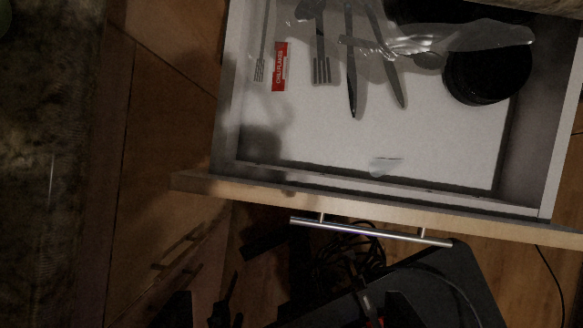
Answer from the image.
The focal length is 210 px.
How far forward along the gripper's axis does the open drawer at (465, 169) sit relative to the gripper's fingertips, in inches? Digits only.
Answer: 7.7
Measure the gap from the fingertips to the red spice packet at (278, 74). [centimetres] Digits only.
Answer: 26.1
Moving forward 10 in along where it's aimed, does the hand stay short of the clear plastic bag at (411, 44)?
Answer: no
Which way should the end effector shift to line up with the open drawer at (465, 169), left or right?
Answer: right
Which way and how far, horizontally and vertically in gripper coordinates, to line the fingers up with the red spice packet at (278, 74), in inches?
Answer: 0.7 left and 6.8 up
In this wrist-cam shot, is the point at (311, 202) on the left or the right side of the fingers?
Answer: right
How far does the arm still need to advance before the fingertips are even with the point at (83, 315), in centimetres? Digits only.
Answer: 13.8
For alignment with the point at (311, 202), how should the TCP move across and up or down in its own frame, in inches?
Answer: 0.9 right and 0.6 up
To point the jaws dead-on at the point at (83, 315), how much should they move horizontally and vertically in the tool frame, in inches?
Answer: 9.9 left and 5.2 down
